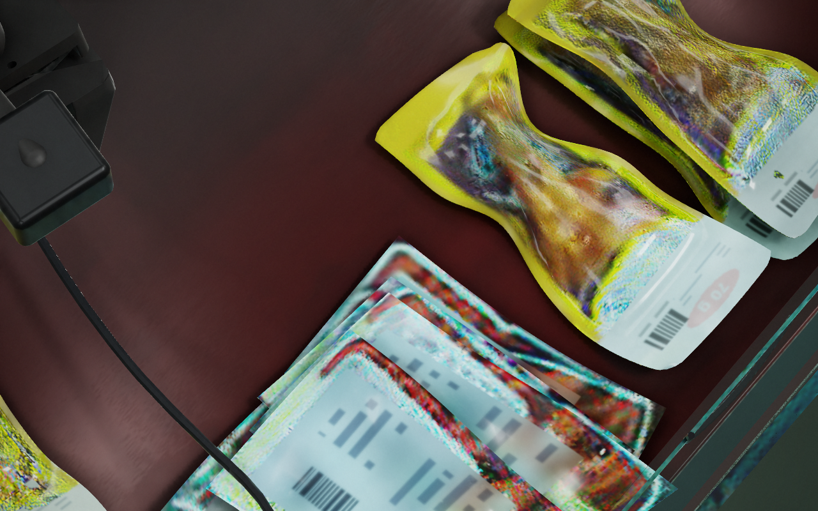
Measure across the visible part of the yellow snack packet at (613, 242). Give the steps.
True span ≈ 17.2 cm
Edge pixels: (420, 91), (718, 324)
Apparent span = sqrt((718 - 420)^2 + (324 - 91)^2) = 378 px
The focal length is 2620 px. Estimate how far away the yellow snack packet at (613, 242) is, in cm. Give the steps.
Distance from the camera = focal length * true span / apparent span = 2620 * 17.2 / 378 = 119.2 cm
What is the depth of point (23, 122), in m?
0.96
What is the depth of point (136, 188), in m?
1.17
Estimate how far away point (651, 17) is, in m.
1.17
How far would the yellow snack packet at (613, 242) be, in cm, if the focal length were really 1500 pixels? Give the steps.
Distance from the camera = focal length * true span / apparent span = 1500 * 17.2 / 378 = 68.3 cm
